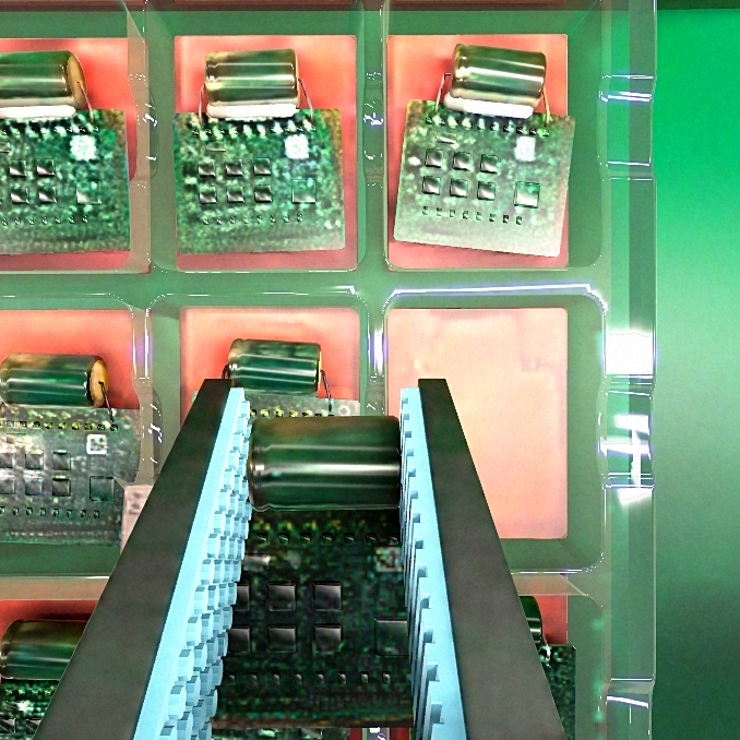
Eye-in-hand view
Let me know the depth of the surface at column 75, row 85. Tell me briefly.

Somewhere near 189 millimetres.

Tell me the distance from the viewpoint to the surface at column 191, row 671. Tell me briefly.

Looks like 71 millimetres.

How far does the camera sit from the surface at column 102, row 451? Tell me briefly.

Approximately 195 millimetres.

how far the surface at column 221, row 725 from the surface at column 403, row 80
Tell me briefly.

Approximately 182 millimetres.

